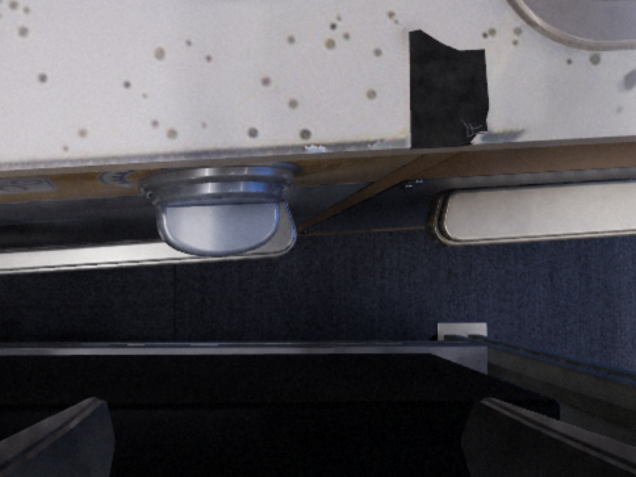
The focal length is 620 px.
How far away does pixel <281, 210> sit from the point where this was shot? 31.7 cm
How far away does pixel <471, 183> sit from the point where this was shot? 32.4 cm
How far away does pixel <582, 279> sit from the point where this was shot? 79.7 cm
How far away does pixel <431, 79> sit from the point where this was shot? 18.6 cm
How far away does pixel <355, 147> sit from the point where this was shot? 18.2 cm
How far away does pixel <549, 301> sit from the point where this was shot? 78.9 cm
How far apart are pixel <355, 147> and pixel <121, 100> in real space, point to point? 6.8 cm
